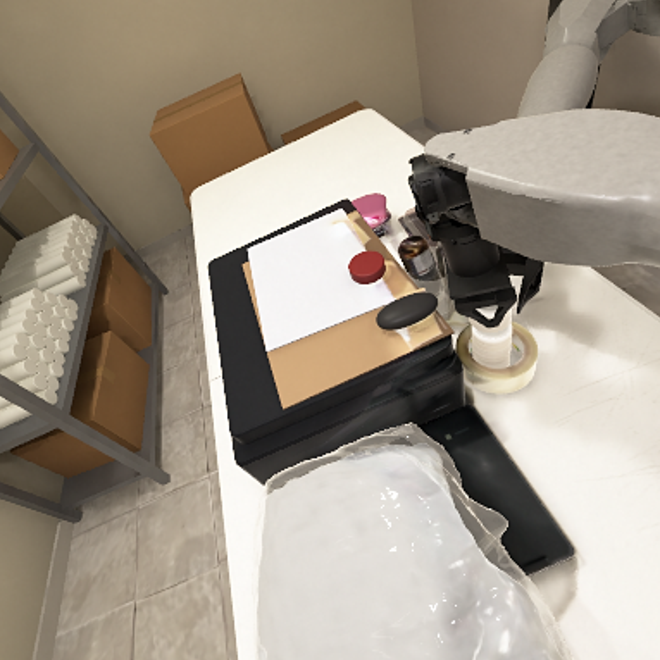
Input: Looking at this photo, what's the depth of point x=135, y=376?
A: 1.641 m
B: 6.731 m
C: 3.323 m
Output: A
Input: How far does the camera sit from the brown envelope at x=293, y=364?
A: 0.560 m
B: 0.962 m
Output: A
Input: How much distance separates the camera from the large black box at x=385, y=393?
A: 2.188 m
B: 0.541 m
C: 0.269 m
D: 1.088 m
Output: B
